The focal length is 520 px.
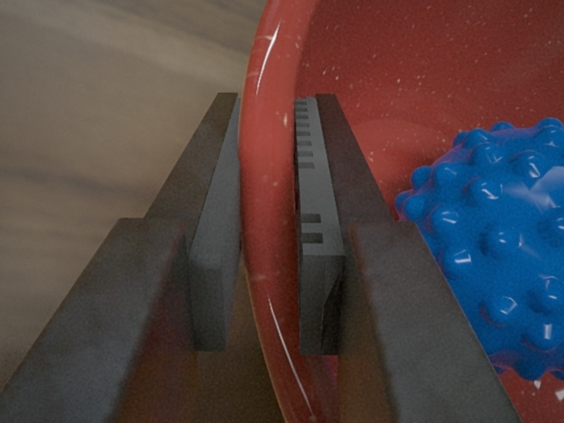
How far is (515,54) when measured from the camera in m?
0.154

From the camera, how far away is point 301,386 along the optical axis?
0.060 meters

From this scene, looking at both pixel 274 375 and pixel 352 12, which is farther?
pixel 352 12

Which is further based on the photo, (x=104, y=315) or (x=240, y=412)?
(x=240, y=412)

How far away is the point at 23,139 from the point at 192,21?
0.058m

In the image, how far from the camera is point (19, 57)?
0.118 m

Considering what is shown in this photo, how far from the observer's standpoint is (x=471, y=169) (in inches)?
4.41

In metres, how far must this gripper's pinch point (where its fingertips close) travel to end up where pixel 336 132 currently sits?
0.023

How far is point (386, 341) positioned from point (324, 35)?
8.7cm

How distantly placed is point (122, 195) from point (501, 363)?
0.094 m

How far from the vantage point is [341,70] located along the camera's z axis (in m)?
0.130

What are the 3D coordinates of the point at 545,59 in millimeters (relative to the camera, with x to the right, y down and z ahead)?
(78, -45, 154)

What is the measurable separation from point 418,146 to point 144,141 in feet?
0.272

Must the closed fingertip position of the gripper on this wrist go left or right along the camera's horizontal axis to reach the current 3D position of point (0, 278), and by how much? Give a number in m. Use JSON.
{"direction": "left", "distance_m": 0.056}

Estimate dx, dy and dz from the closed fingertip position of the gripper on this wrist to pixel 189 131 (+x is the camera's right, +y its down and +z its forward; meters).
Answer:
(-0.023, -0.005, 0.038)

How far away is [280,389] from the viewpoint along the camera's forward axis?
6.1cm

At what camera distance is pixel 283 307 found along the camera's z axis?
6.2 centimetres

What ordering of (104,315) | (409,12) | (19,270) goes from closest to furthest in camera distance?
1. (104,315)
2. (19,270)
3. (409,12)

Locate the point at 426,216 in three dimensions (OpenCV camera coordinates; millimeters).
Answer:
(32, 1, 116)

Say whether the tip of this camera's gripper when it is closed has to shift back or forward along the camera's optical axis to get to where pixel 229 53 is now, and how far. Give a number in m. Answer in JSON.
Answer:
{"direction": "forward", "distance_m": 0.051}

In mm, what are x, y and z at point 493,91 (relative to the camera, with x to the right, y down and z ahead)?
(66, -37, 161)

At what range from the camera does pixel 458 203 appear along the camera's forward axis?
110 millimetres

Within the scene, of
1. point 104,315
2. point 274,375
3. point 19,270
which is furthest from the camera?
point 19,270

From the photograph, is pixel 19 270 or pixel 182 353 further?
pixel 19 270

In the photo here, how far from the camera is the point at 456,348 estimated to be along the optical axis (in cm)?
3.1

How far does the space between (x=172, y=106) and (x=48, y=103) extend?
0.030m
